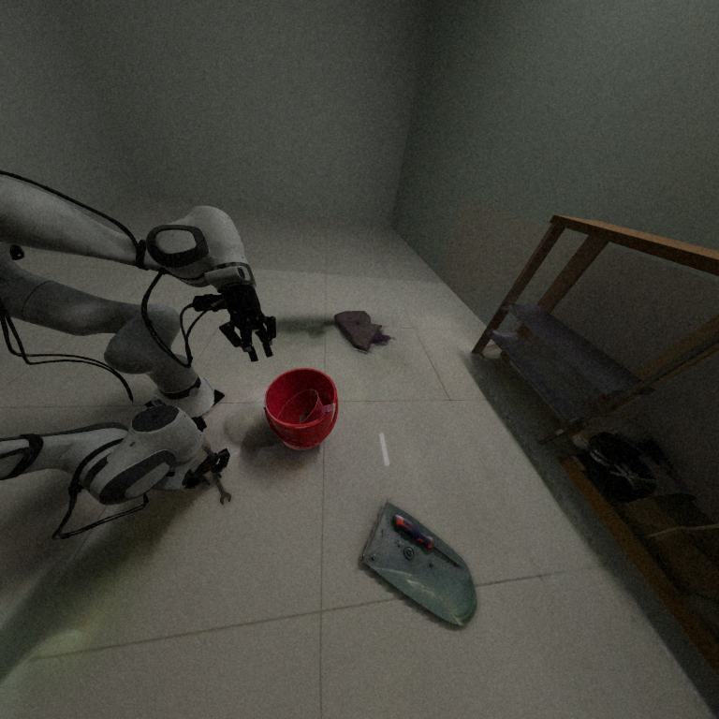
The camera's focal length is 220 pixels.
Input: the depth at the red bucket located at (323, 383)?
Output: 31.7 inches
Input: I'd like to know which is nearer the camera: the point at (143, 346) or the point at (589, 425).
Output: the point at (143, 346)
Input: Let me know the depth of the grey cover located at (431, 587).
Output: 22.1 inches
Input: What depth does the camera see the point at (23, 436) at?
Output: 13.7 inches
